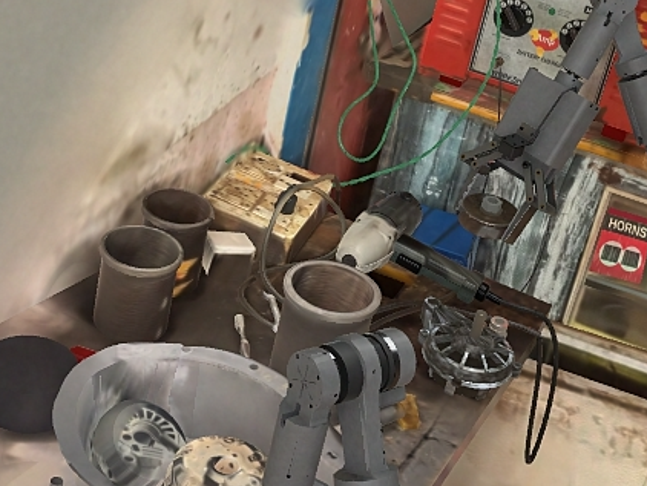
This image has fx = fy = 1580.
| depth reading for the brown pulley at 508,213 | 199 centimeters |
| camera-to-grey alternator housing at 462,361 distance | 209 centimeters |
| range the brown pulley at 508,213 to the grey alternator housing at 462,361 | 22 centimeters |
